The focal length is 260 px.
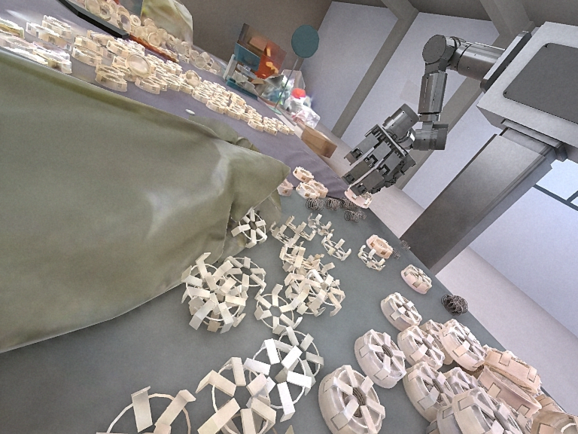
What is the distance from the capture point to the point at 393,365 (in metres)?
0.321

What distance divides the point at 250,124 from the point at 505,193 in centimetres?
82.2

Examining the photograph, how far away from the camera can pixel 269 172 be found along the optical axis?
1.324 ft

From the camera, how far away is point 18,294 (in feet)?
0.475

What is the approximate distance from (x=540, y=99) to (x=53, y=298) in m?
0.972

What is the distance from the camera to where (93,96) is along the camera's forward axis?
25.8 centimetres

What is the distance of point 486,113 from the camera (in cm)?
76.7

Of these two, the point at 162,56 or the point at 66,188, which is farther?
the point at 162,56

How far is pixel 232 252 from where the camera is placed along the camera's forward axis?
359mm

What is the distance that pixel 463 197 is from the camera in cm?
76.8

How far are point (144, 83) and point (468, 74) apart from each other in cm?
98.9

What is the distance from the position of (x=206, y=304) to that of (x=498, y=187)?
81.3cm

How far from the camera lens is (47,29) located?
2.218 ft

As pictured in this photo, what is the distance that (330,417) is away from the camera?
241mm

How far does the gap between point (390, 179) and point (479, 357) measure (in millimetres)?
390

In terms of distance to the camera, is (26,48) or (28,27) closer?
(26,48)

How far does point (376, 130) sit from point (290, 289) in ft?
1.287

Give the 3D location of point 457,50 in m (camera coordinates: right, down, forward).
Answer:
(0.550, -0.545, 0.847)

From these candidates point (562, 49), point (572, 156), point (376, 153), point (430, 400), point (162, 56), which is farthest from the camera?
point (162, 56)

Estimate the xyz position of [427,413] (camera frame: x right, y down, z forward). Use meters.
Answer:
(0.161, 0.228, 0.301)

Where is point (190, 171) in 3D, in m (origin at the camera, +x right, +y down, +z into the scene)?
(-0.107, -0.049, 0.279)

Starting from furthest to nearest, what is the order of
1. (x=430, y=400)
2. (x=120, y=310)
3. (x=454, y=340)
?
(x=454, y=340) > (x=430, y=400) > (x=120, y=310)

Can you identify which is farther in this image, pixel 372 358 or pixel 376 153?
pixel 376 153
